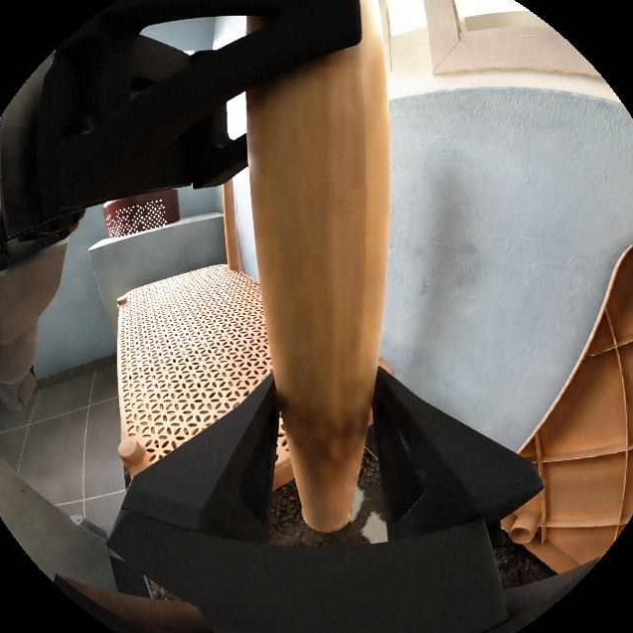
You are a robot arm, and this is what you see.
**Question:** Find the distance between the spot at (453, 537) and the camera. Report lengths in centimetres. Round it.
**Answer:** Around 3 cm

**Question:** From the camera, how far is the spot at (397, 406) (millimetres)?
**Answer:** Around 72 mm

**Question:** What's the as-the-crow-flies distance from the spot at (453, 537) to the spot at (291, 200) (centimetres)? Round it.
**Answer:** Around 7 cm

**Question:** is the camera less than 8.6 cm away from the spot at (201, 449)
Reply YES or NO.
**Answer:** YES

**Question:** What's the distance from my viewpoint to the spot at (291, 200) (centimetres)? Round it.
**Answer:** Around 5 cm

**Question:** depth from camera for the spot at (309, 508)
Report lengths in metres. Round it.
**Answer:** Around 0.14 m

